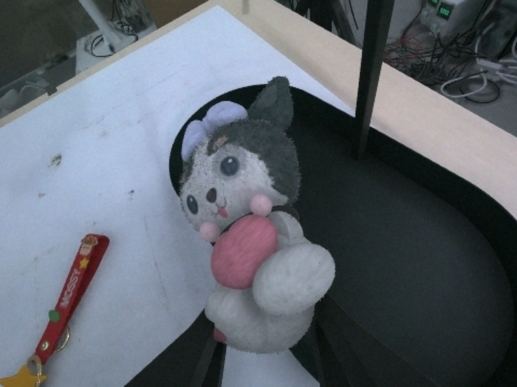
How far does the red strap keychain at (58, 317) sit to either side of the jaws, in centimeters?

17.4 centimeters to the left

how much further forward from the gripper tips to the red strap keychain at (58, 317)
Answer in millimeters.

About 58 millimeters

